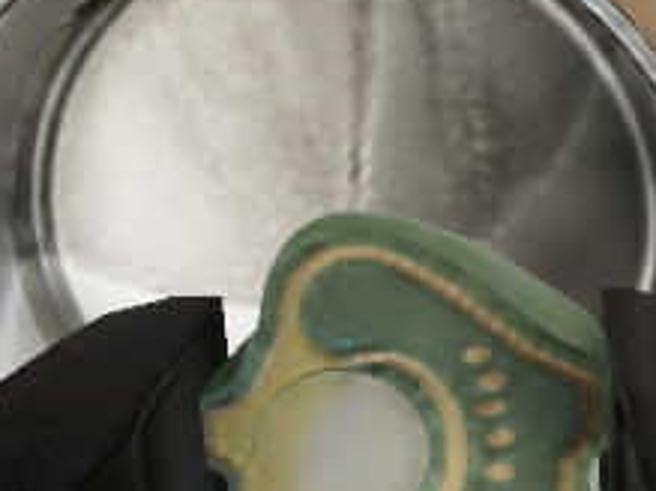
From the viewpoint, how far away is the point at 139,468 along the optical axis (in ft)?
0.397

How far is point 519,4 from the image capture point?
17.4cm

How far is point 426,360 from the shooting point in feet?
0.441

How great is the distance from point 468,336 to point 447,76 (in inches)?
2.14

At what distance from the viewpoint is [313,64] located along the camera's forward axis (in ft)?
0.591

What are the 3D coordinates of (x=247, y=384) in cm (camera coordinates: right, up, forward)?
(-0.8, -1.4, 13.8)

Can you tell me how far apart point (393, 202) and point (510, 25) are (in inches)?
1.10

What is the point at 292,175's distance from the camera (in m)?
0.186

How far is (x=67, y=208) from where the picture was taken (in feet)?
0.632

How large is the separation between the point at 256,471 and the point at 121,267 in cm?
6.0

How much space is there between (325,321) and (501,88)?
0.055m

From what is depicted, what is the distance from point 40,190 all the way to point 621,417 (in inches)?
3.98

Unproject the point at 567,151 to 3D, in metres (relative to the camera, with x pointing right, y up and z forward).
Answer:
(0.031, 0.012, 0.179)

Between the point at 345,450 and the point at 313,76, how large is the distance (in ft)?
0.195

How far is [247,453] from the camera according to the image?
141mm

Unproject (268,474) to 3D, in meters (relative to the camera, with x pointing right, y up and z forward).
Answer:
(-0.006, -0.023, 0.141)

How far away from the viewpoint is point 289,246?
5.26 inches

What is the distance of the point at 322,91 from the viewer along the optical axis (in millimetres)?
181
